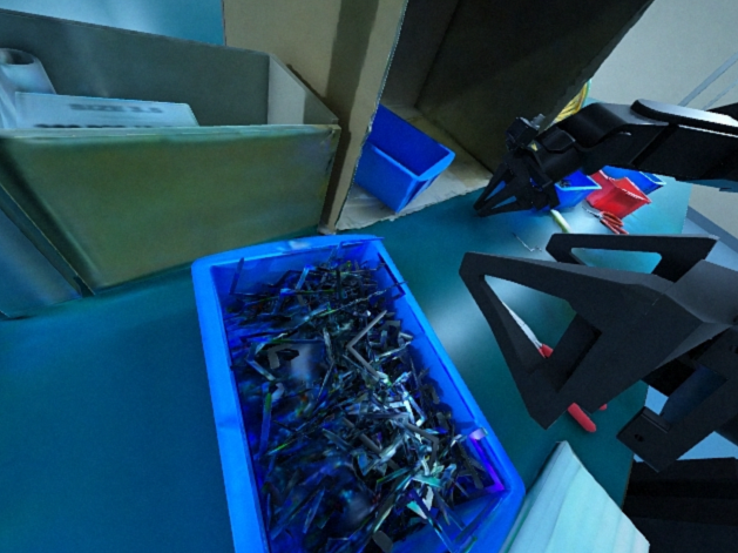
> How far would I have to move to get from the spot at pixel [217, 268] to the open rectangular container at pixel [116, 217] in a straight line?
roughly 2.4 inches
> Is the open rectangular container at pixel [116, 217] less than 3 inches away from where the picture was taken?
no
> Tell me how far into the scene the spot at pixel [217, 268] sits, measured from the camera.
roughly 6.7 inches
> Which lies at a shorter distance from the camera: the spot at pixel [522, 271] or the spot at pixel [672, 141]?
the spot at pixel [522, 271]
> The spot at pixel [444, 229] — depth?
roughly 14.8 inches
> farther from camera: the spot at pixel [691, 249] or the spot at pixel [92, 5]?
the spot at pixel [92, 5]
> camera to the spot at pixel [54, 517] distance pls
roughly 5.6 inches
